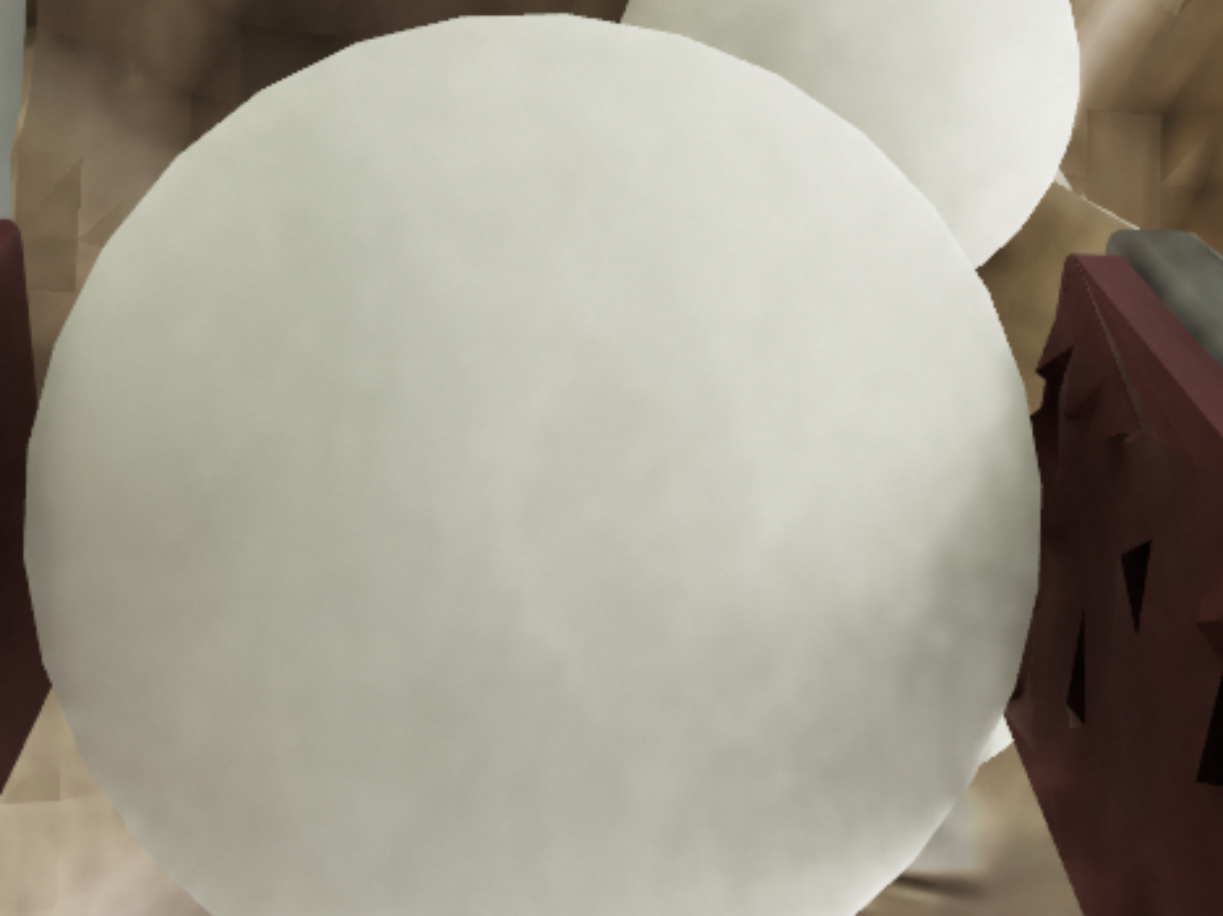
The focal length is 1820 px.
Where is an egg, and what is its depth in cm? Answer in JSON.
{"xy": [473, 685], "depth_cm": 5.6}
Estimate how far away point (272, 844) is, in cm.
6.1
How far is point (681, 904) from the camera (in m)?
0.06
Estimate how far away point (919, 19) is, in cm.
14.7
